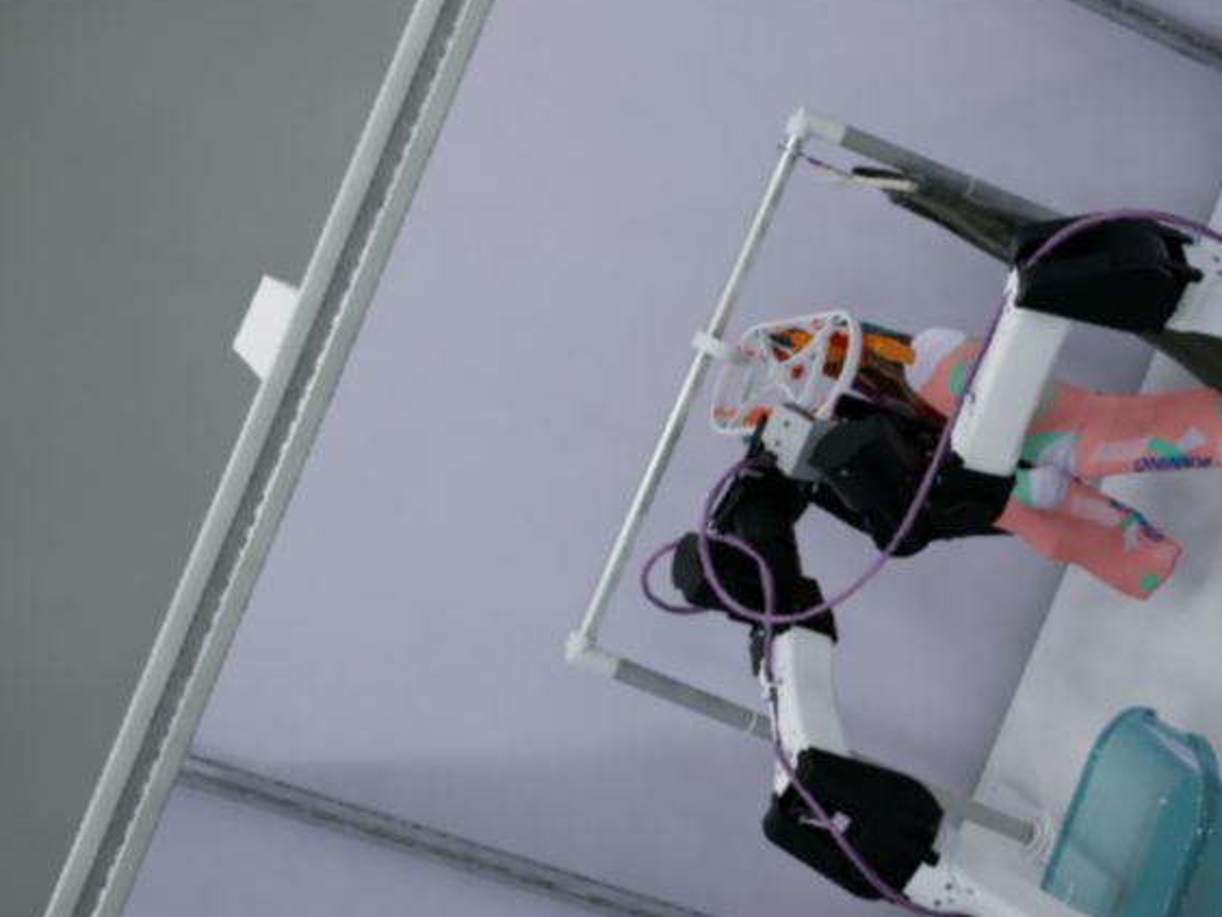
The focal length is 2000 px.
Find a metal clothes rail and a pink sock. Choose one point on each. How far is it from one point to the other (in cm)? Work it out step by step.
Metal clothes rail: at (594, 610), depth ≈ 203.1 cm
Pink sock: at (1103, 549), depth ≈ 208.8 cm
Offset in the image plane ≈ 52.8 cm
Depth offset = 208.8 - 203.1 = 5.7 cm
Distance = sqrt(offset in the image plane^2 + depth offset^2) = sqrt(52.8^2 + 5.7^2) = 53.1 cm
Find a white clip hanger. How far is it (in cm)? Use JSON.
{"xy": [854, 339], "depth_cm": 195.6}
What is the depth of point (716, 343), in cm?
201.8
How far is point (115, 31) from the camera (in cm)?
317.6
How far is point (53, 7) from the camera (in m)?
3.149
